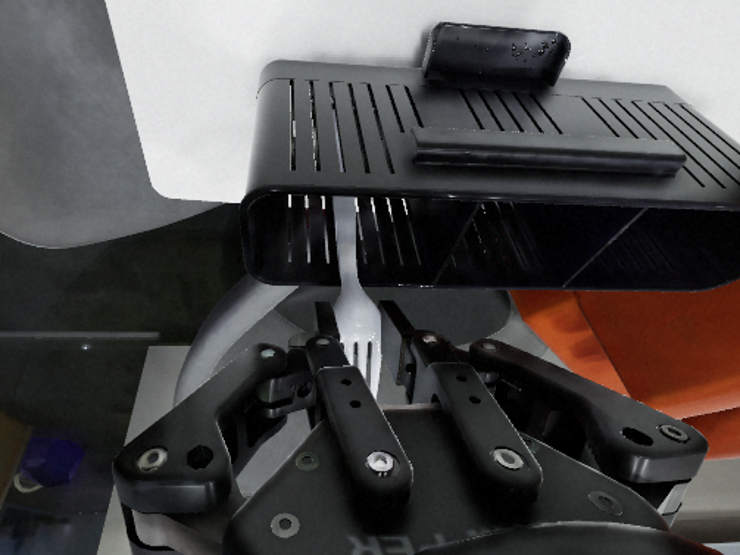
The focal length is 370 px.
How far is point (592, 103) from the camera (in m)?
0.20
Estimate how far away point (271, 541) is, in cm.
6.3
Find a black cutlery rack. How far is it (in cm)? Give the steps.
Position in the image: (720, 221)
Edges: (510, 289), (517, 92)
Span in the image = sqrt((517 - 510)**2 + (289 - 92)**2) = 197 px
True span ~ 10.6 cm
Distance = focal length * true span / span in the image = 370 * 10.6 / 197 = 19.9 cm
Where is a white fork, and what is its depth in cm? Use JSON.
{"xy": [352, 315], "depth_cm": 16.2}
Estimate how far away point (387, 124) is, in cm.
17.0
